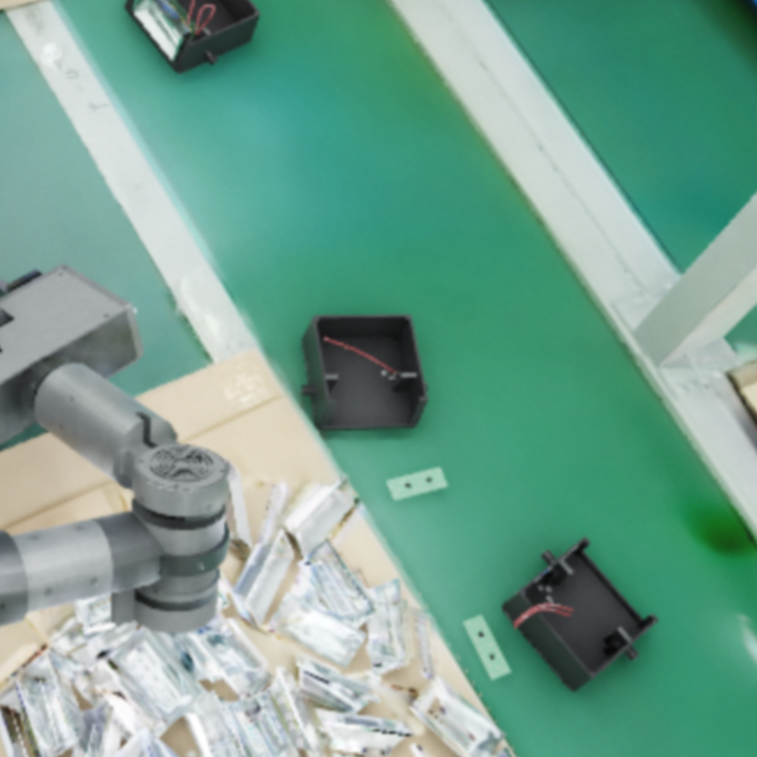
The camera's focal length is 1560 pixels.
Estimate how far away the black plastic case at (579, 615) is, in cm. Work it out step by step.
Actual size ≈ 8.3 cm
Opposite edges: (541, 571), (615, 657)
Size in the image = √((615 - 541)² + (657 - 571)²) = 113 px
Depth = focal length · actual size / size in the image = 1560 · 8.3 / 113 = 114.6 cm
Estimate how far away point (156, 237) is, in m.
1.247
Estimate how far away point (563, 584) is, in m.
1.184
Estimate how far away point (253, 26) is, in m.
1.342
